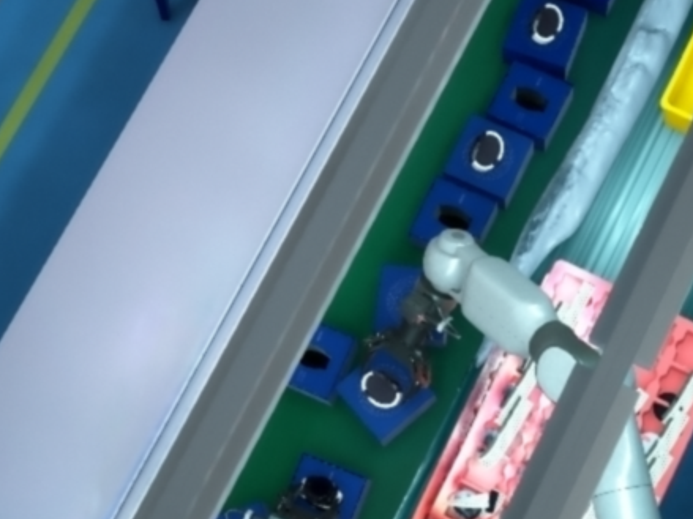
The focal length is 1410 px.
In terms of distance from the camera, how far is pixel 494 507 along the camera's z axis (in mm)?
2319

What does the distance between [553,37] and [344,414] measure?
0.788m

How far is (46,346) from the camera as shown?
2.642 meters

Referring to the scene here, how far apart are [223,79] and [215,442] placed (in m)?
1.460

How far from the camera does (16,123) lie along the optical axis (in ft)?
11.948

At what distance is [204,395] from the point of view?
1.404 meters

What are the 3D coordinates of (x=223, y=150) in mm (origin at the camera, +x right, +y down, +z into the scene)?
(-236, -209, 2694)

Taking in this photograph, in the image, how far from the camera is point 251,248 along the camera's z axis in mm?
2639

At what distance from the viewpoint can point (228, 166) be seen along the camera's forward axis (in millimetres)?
2685

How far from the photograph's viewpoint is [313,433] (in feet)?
8.341

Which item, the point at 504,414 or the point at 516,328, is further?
the point at 504,414

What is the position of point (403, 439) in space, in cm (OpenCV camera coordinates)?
(10.2, 32.0, 251.9)

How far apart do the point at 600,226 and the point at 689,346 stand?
0.300 m

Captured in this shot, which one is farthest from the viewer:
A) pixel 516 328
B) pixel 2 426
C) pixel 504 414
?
pixel 2 426

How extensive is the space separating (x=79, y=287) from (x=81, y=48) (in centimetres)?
119.4

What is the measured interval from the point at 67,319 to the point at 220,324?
0.293 m

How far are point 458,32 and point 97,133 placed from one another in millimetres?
2274

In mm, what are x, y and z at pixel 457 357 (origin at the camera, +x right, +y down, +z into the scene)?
(200, 176, 2543)

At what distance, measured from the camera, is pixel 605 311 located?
137.5cm

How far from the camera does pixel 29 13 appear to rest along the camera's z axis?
371.7 cm

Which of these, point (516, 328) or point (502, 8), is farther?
point (502, 8)

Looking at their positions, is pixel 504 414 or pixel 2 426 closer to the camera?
pixel 504 414

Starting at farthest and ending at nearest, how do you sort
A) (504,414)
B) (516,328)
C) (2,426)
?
(2,426)
(504,414)
(516,328)
